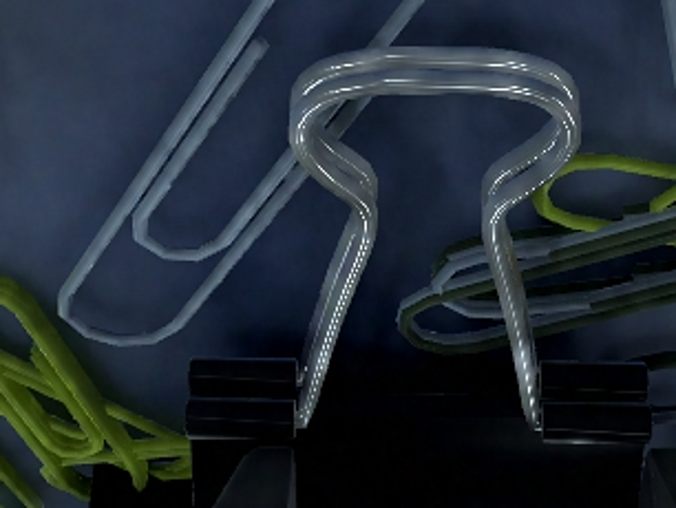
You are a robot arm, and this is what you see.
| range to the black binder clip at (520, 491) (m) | 0.108 |
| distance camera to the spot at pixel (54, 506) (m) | 0.135 |
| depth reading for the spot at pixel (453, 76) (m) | 0.079 |
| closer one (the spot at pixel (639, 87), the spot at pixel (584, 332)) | spot at pixel (639, 87) |
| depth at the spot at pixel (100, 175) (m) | 0.095 |
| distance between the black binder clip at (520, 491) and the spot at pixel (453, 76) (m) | 0.040 |
